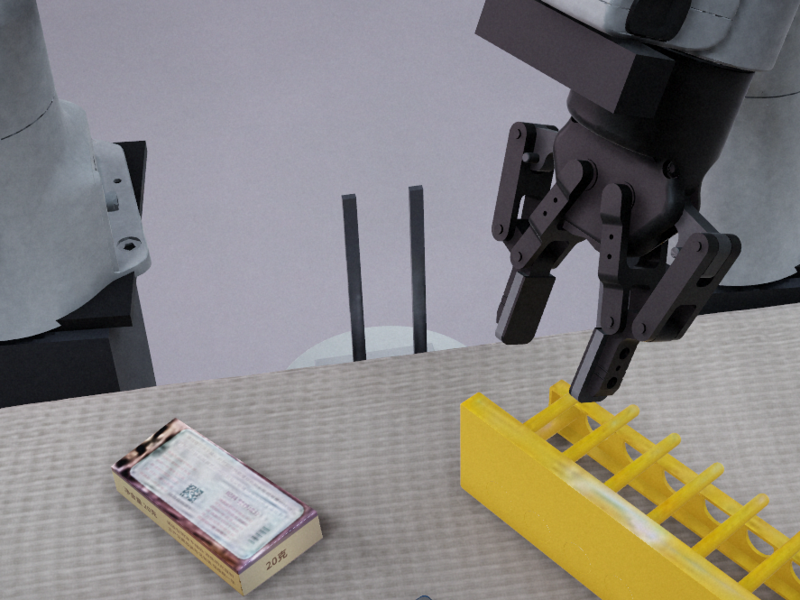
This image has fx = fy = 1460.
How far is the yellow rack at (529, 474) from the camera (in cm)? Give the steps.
Actual size ≈ 9.0 cm
Edges: (592, 592), (690, 469)
Size in pixels = √((690 - 592)² + (592 - 469)²) = 157 px
Distance from the camera = focal length · actual size / size in pixels = 1460 · 9.0 / 157 = 83.7 cm
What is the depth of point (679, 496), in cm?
77.1
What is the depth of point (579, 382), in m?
0.687
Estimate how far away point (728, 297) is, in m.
0.996
